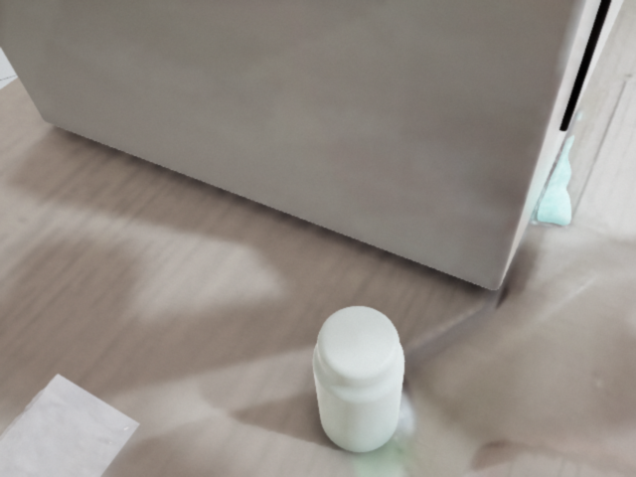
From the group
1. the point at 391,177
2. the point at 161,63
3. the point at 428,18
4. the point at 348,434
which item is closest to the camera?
the point at 428,18

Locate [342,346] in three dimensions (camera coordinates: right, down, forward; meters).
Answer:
(0.010, 0.044, 0.223)

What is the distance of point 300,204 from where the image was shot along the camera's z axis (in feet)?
1.14

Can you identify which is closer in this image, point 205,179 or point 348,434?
point 348,434

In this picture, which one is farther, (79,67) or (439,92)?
(79,67)

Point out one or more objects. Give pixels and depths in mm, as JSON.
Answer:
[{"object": "small white container", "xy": [375, 360], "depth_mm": 219}]

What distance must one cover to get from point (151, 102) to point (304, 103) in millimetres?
123

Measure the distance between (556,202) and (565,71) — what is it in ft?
0.55

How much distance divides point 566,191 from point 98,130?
33.7cm

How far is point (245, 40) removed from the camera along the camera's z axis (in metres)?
0.27

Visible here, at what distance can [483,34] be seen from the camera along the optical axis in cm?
20.6

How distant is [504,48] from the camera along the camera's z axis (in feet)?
0.68

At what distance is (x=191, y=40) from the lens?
29.1cm

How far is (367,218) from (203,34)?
0.440ft

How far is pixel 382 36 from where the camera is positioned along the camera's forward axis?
0.753 ft

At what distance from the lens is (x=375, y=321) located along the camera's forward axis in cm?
23.0

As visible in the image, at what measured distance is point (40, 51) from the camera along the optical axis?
375mm

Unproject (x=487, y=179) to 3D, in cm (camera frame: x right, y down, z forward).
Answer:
(7.9, -2.7, 25.6)
